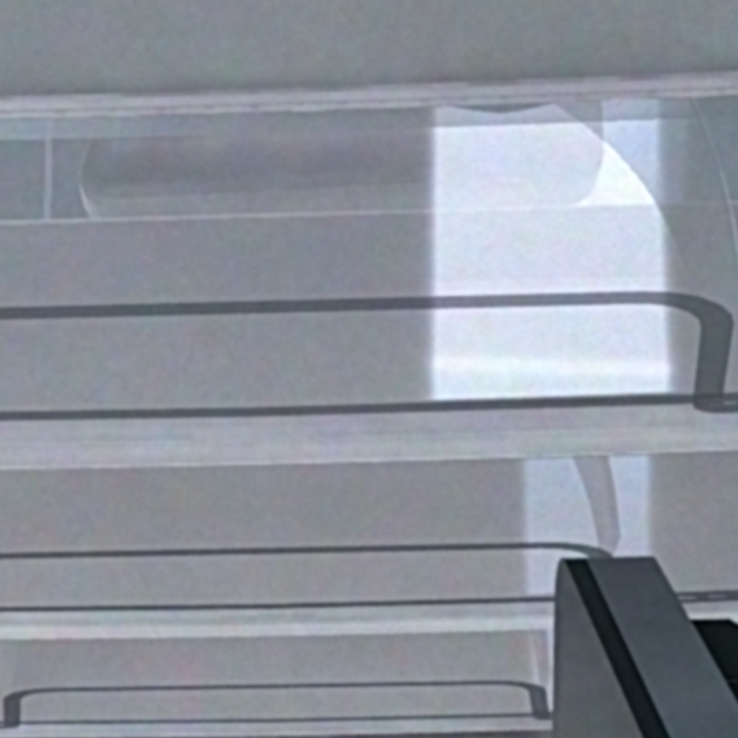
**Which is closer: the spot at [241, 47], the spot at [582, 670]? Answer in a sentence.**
It looks like the spot at [241, 47] is nearer.

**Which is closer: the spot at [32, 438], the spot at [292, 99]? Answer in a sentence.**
It looks like the spot at [292, 99] is nearer.

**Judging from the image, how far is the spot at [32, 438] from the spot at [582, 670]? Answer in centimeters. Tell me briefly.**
Close to 5.1cm.

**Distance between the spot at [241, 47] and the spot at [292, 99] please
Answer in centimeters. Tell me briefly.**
About 0.6cm, straight-line.

